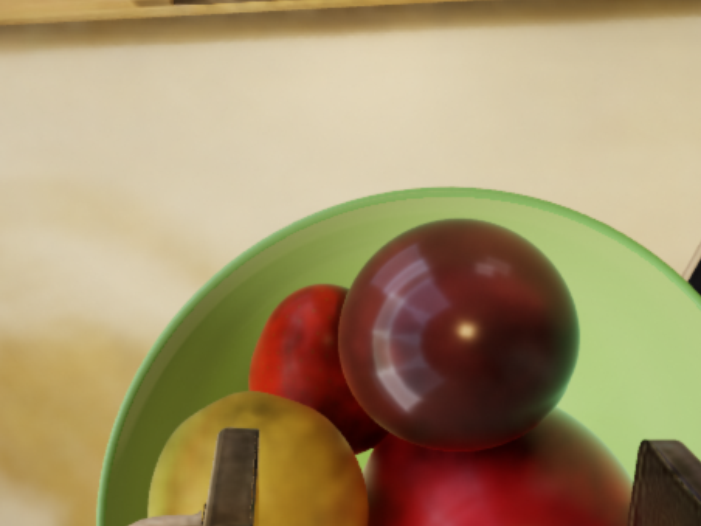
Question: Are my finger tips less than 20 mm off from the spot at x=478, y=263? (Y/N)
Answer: N

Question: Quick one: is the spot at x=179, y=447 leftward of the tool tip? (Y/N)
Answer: Y

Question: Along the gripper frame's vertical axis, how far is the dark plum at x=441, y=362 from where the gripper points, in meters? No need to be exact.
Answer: 0.01 m up

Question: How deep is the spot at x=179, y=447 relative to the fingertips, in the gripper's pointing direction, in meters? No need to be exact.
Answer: 0.04 m

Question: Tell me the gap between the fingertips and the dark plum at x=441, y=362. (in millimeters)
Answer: 32 mm

